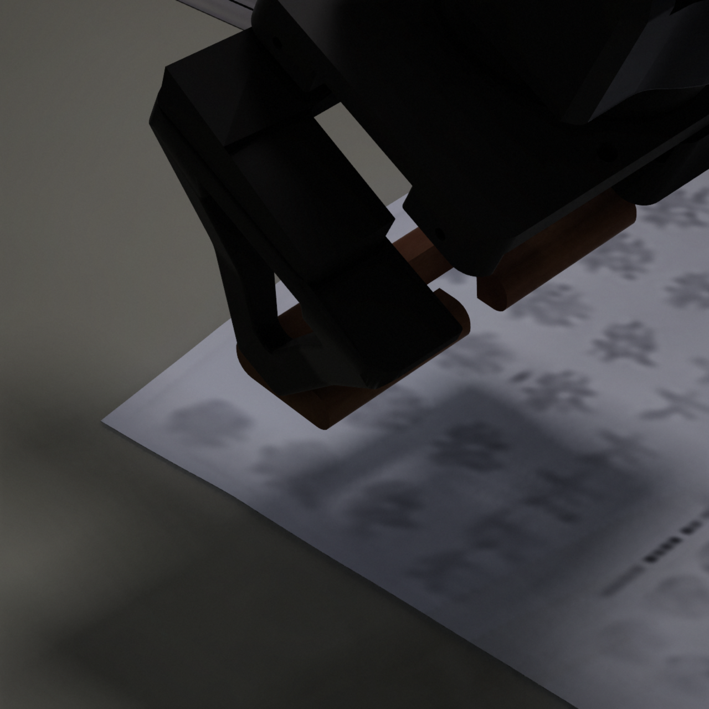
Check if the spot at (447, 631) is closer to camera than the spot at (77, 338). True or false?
True.

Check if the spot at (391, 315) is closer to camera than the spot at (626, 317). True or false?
True.

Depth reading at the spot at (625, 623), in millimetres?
547

